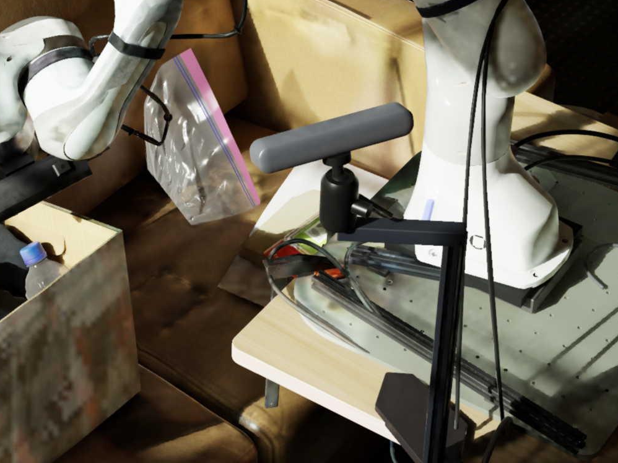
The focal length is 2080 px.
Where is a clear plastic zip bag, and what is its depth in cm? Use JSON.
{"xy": [196, 142], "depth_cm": 318.0}
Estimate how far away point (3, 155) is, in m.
2.52
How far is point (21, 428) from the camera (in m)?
2.68
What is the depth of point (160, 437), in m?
2.82
